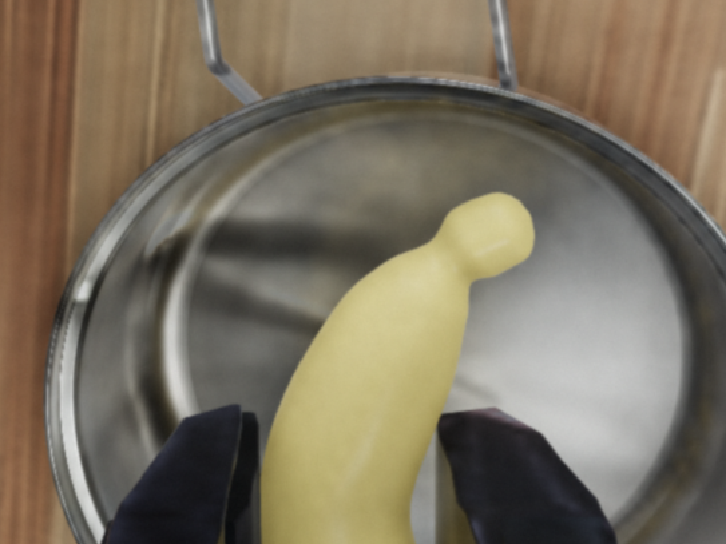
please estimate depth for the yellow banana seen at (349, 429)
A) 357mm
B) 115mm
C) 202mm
C
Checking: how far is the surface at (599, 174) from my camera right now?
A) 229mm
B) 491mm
A
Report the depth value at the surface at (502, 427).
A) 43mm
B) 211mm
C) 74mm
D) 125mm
B
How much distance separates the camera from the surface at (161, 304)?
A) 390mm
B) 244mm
B
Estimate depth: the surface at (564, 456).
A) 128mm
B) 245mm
B
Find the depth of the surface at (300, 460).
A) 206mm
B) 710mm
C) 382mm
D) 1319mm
A
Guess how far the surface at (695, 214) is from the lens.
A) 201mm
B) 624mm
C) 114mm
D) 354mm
A
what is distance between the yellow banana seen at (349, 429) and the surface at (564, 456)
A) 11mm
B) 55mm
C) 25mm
B
